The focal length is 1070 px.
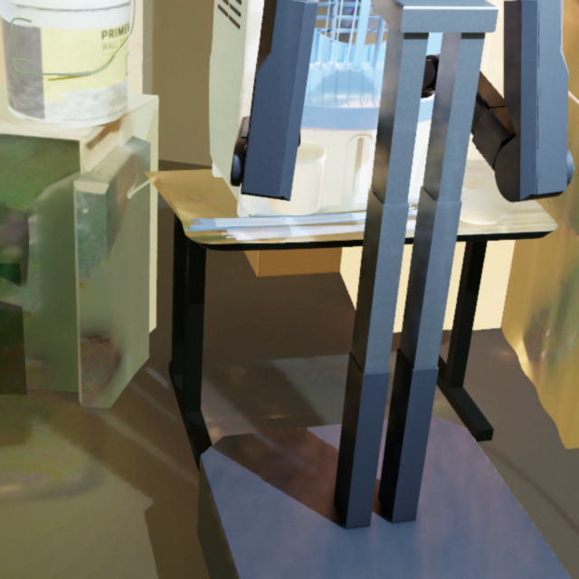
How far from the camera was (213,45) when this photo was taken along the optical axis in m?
2.524

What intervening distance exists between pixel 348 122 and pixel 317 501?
82.7 cm

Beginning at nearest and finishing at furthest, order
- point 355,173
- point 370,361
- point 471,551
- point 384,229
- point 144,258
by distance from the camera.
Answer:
point 384,229
point 370,361
point 471,551
point 355,173
point 144,258

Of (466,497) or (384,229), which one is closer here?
(384,229)

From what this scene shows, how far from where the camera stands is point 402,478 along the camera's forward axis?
2027mm

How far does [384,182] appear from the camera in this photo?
1737mm

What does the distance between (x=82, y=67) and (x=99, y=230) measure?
382 mm

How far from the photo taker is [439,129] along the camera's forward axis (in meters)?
1.746

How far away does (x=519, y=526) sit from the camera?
209.2cm

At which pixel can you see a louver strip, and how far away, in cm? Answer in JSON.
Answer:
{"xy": [349, 216], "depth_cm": 246.8}

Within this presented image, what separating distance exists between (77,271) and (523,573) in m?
1.280

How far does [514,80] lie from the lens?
1.792m

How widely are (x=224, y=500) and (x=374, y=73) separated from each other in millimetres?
968

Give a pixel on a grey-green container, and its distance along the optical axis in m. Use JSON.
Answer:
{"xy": [123, 190], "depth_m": 2.608}

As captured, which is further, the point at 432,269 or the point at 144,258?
the point at 144,258

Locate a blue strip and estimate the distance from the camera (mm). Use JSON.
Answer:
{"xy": [203, 227], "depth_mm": 2375}

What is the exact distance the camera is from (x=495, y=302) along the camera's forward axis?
3262 millimetres

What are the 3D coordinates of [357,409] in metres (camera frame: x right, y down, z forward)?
(0.124, 0.217, 1.932)

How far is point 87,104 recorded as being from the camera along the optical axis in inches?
98.83

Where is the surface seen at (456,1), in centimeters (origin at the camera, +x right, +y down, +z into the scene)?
(25.6, -44.2, 163.7)
